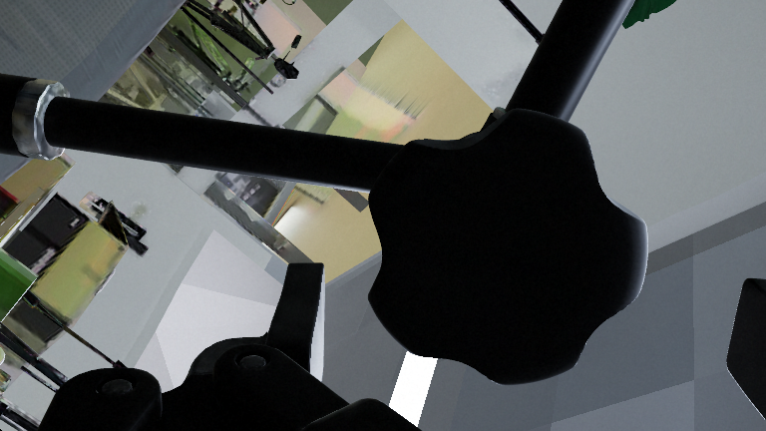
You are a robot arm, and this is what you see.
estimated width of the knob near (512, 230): 6.5 centimeters
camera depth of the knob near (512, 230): 18.5 centimeters
